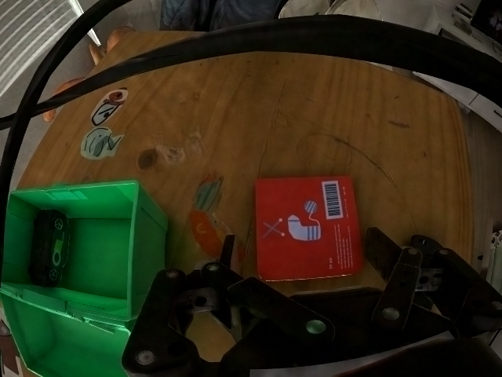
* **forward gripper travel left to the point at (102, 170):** 4.9 cm
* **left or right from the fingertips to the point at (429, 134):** right
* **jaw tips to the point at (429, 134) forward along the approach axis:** 6.4 cm
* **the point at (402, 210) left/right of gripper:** right
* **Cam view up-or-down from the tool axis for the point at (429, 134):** up
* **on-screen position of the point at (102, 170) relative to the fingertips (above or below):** above
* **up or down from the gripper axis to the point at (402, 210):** up
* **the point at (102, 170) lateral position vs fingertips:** left: 17.9 cm
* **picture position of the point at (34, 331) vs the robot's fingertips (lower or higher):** lower
